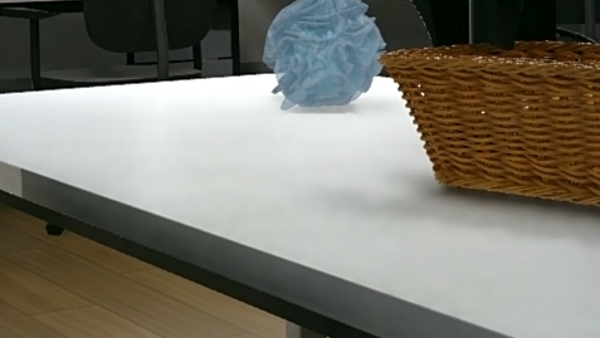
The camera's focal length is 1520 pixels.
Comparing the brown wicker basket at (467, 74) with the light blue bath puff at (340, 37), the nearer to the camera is the brown wicker basket.
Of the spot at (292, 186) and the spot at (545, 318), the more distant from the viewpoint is the spot at (292, 186).
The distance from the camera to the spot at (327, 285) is 81.3 centimetres.
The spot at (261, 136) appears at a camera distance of 135.3 centimetres.
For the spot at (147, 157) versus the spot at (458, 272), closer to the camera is the spot at (458, 272).
